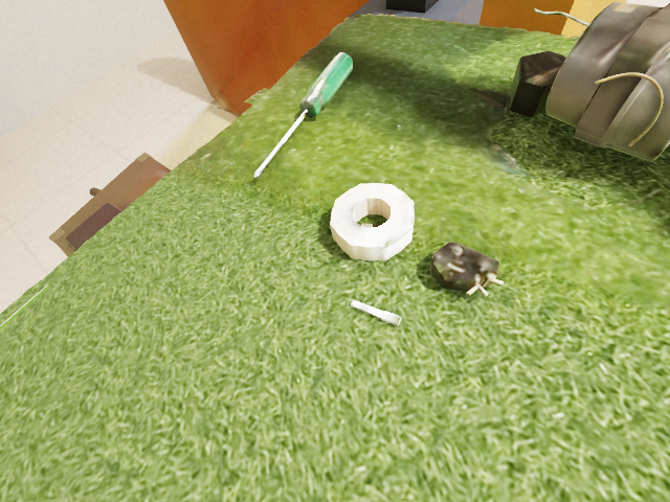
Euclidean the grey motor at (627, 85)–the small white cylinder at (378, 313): 8.0 inches
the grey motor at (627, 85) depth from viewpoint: 7.5 inches
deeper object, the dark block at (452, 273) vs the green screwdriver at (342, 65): the green screwdriver
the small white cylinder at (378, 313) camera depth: 7.5 inches
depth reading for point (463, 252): 7.6 inches
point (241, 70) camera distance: 53.8 inches
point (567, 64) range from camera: 8.2 inches
